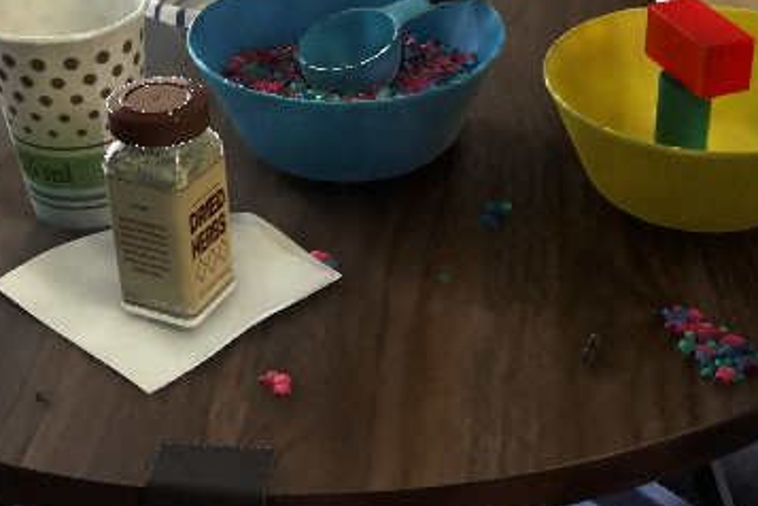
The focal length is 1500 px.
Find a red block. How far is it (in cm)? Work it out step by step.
Location: (718, 62)
Opposite edges: (647, 12), (749, 83)
Size in the image = sqrt((749 - 647)^2 + (83 - 12)^2) = 124 px
Actual size ≈ 6.7 cm
Depth = focal length * actual size / size in the image = 1500 * 6.7 / 124 = 81.0 cm
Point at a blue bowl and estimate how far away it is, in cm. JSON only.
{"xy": [302, 147], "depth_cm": 79.2}
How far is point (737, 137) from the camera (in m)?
0.863
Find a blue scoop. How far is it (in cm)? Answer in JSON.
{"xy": [370, 35], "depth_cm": 87.3}
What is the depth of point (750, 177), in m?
0.737
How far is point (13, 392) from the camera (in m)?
0.670
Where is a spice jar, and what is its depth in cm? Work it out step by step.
Location: (187, 281)
Opposite edges: (113, 236), (228, 225)
Size in the image = sqrt((228 - 113)^2 + (236 - 225)^2) = 116 px
Actual size ≈ 5.3 cm
Depth = focal length * actual size / size in the image = 1500 * 5.3 / 116 = 68.5 cm
